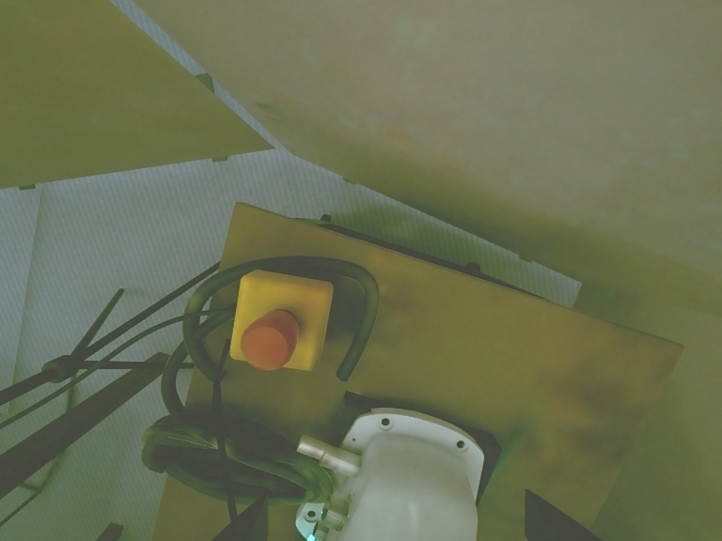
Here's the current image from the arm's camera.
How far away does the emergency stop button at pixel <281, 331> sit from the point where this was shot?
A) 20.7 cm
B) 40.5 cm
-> A
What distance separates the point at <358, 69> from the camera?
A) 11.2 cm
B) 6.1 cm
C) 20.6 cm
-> C
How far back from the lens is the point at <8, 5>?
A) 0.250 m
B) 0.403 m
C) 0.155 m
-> A
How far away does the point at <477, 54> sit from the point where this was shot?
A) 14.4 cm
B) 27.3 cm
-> A
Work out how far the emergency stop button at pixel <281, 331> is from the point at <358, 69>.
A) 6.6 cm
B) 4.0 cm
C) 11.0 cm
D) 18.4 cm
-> D
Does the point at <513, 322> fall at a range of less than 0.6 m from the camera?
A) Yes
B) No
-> A
